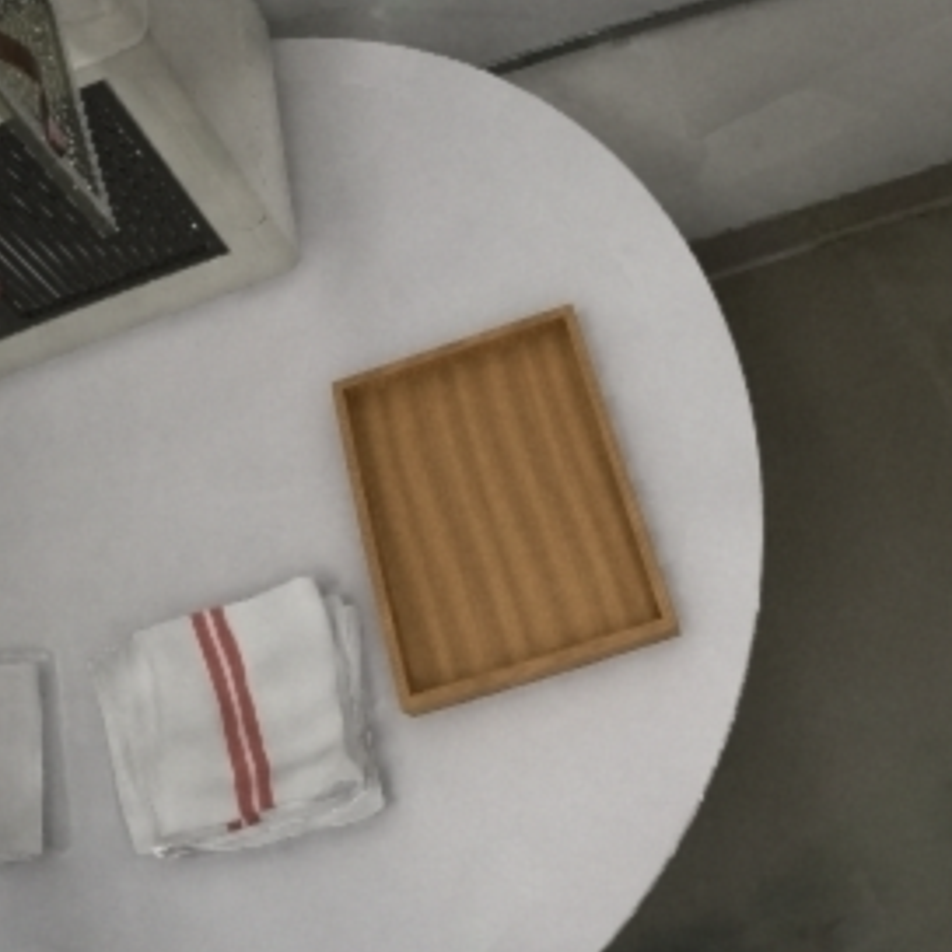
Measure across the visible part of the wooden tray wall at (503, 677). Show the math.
Actual span ≈ 16.6 cm
Opposite edges: (413, 705), (668, 627)
Span in the image = √((668 − 413)² + (705 − 627)²) = 267 px
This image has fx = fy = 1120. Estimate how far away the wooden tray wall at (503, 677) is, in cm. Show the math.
Depth = focal length × actual span / span in the image = 1120 × 16.6 / 267 = 69.6 cm
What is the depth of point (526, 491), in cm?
73.4
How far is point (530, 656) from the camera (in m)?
0.680
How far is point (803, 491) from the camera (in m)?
1.494
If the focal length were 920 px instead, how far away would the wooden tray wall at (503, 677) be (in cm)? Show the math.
Depth = focal length × actual span / span in the image = 920 × 16.6 / 267 = 57.2 cm
